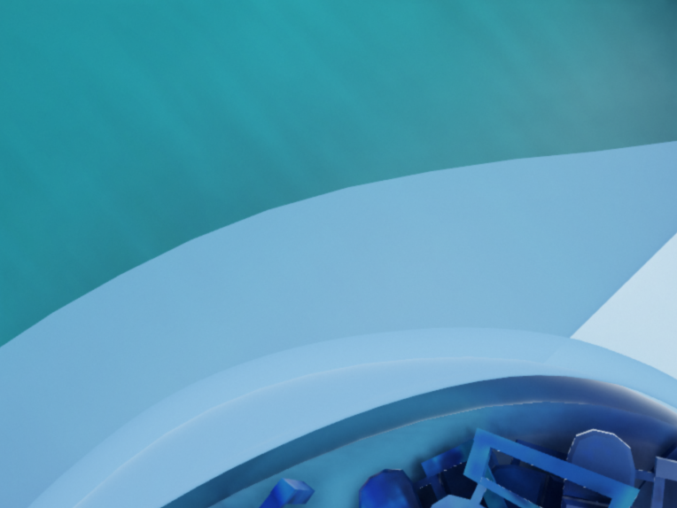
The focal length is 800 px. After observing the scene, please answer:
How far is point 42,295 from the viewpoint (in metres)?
0.23

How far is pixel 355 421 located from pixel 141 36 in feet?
0.46

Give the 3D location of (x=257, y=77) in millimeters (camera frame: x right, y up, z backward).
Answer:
(-24, 52, -235)

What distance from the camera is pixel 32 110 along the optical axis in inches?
9.22

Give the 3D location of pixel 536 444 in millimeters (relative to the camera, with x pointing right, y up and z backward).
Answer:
(34, -33, -139)

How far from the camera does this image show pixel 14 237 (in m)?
0.23

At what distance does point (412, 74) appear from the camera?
9.24 inches

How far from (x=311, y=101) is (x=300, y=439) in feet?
0.37

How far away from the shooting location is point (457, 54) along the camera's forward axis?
0.771 ft

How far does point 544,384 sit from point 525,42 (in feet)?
0.40

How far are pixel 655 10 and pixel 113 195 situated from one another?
0.17 meters

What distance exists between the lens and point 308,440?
0.500 feet

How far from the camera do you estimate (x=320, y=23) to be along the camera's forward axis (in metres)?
0.24

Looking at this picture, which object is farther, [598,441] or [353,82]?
[353,82]

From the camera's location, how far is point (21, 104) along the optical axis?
23.4cm

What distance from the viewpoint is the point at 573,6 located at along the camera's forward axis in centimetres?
23.6

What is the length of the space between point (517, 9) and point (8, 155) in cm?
15.5

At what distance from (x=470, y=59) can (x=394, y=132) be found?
31 millimetres

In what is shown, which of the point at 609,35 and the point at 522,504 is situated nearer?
the point at 522,504

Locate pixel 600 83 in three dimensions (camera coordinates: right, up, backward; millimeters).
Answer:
(77, 50, -234)
